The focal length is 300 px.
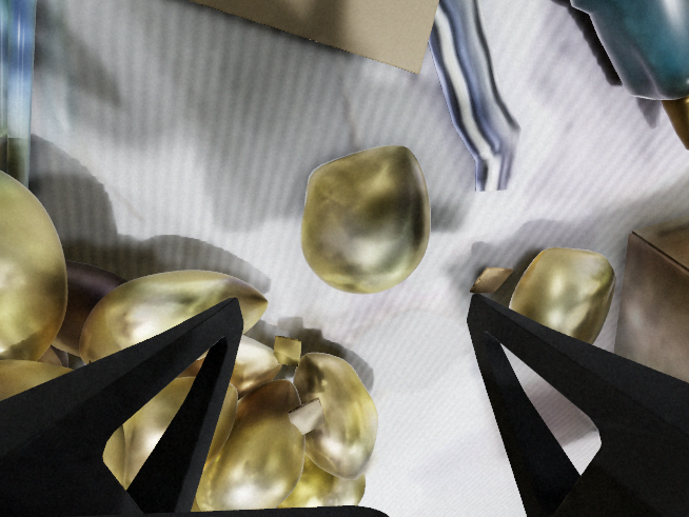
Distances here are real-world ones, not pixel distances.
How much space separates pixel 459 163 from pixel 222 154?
124mm

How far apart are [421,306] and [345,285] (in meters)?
0.072

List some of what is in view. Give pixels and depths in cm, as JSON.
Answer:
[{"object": "gold ornament", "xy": [345, 240], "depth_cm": 14.6}]

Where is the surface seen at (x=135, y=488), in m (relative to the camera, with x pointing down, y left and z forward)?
(0.059, 0.054, 0.085)

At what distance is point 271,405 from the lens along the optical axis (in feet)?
0.586

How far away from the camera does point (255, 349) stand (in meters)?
0.198

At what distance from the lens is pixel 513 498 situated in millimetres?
356

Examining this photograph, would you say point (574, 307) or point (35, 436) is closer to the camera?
point (35, 436)

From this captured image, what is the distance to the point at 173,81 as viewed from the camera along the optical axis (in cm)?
14.1

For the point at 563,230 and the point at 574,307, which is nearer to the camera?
the point at 574,307

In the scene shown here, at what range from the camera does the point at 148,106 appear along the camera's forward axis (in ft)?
0.482

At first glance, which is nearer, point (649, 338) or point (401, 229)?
point (401, 229)

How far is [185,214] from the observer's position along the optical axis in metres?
0.176

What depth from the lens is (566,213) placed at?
0.164 m

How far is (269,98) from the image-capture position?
0.142 meters

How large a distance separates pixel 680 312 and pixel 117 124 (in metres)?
0.304

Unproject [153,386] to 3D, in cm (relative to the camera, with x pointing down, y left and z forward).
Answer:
(2.9, 4.2, 7.2)

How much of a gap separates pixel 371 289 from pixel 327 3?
12.8 cm
